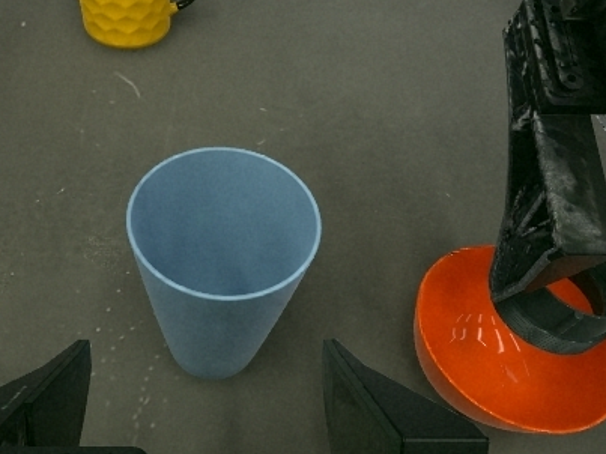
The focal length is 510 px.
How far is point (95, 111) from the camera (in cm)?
43.7
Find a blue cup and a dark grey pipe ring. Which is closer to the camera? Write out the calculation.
Blue cup: at (232, 220), depth ≈ 28.3 cm
Dark grey pipe ring: at (539, 320), depth ≈ 23.3 cm
Comparison: 23.3 < 28.3
Closer to the camera: dark grey pipe ring
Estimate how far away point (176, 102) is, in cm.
45.1
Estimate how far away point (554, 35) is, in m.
0.186
